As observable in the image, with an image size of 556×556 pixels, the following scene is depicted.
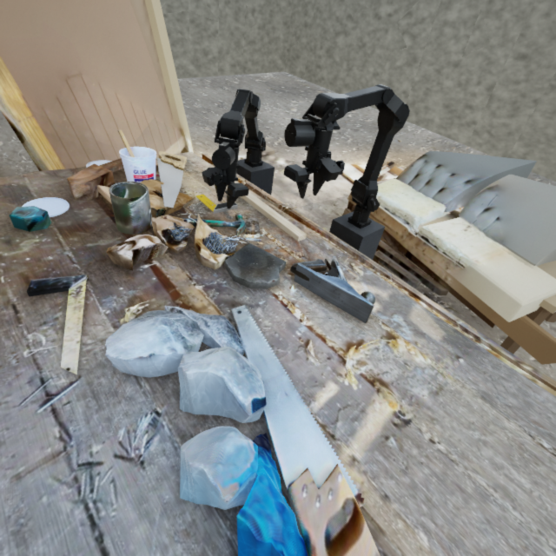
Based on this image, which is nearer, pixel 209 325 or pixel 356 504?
pixel 356 504

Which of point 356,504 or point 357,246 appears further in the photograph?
point 357,246

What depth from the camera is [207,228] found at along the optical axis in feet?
3.125

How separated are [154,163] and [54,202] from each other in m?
0.346

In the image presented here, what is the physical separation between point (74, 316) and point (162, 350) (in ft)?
0.811

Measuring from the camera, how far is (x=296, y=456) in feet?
1.712

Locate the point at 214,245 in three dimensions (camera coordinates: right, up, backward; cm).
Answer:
(-18.3, 9.3, -94.3)

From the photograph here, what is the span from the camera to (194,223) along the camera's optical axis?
1.027 metres

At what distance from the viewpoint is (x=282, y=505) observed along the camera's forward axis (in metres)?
0.436

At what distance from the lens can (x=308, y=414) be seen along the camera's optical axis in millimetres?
585

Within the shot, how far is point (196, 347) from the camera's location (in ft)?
2.189

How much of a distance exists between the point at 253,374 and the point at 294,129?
0.616 metres

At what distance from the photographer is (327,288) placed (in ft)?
2.730

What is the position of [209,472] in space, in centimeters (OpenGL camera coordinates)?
(-8.9, -25.3, -42.9)

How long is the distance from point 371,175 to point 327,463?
0.863 metres

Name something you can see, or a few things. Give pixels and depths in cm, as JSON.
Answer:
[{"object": "handsaw", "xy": [298, 449], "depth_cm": 53.1}, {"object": "metal can", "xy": [129, 217], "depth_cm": 93.3}, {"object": "dark teal block", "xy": [29, 223], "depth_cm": 90.4}]

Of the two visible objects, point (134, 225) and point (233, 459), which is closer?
point (233, 459)

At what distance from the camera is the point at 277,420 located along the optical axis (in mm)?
565
